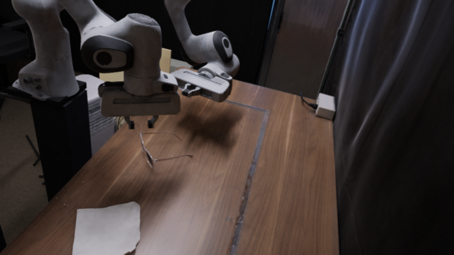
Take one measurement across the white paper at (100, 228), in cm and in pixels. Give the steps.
Physical size ~ 14.7 cm
Edge pixels: (75, 228), (139, 228)
Apparent size = 139 - 75 = 64 px
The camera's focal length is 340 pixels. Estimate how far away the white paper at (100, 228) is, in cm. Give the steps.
Depth = focal length * physical size / apparent size = 340 * 14.7 / 64 = 78.1 cm
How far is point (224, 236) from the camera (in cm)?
86.2
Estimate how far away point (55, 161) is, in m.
1.382
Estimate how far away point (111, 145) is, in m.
1.083
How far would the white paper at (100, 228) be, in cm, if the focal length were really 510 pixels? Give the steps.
Depth = focal length * physical size / apparent size = 510 * 14.7 / 64 = 117.1 cm
